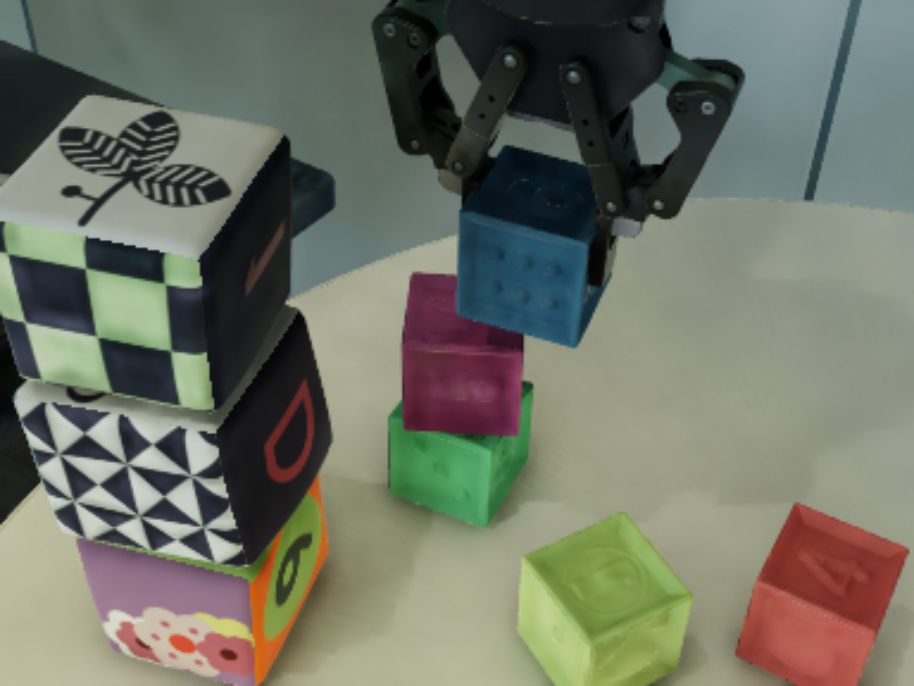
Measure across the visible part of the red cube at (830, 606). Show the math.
Physical span ~ 5.5 cm
Opposite edges: (757, 577), (880, 627)
Span in the image = sqrt((880 - 757)**2 + (627 - 577)**2) = 133 px
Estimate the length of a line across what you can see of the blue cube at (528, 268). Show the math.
Physical span ~ 7.6 cm
Opposite edges: (512, 330), (558, 157)
Span in the image = sqrt((558 - 512)**2 + (330 - 157)**2) = 179 px
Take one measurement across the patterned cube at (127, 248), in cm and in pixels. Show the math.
Physical span ~ 10.2 cm
Opposite edges: (101, 392), (154, 105)
Span in the image = sqrt((154 - 101)**2 + (392 - 105)**2) = 292 px
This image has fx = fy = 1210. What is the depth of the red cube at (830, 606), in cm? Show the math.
Depth = focal length * physical span / span in the image = 1210 * 5.5 / 133 = 50.0 cm
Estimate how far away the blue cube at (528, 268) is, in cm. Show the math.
Depth = focal length * physical span / span in the image = 1210 * 7.6 / 179 = 51.4 cm
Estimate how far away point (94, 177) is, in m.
0.395
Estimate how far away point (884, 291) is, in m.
0.778
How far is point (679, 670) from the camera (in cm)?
54.9
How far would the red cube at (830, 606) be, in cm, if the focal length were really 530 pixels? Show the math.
Depth = focal length * physical span / span in the image = 530 * 5.5 / 133 = 21.9 cm
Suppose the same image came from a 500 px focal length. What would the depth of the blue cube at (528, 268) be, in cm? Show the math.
Depth = focal length * physical span / span in the image = 500 * 7.6 / 179 = 21.2 cm
